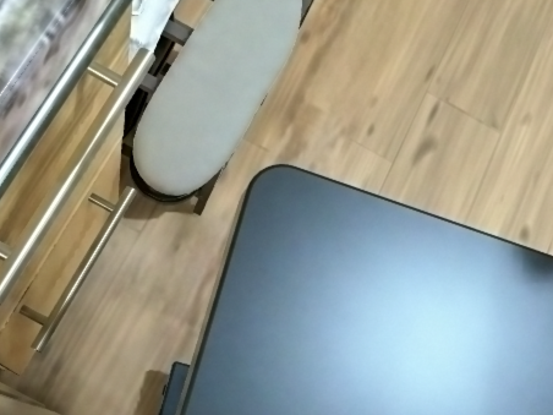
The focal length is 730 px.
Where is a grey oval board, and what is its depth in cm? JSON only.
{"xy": [215, 65], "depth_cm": 79.8}
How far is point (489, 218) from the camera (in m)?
1.236
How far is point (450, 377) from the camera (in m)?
0.318
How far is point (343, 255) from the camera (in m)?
0.322
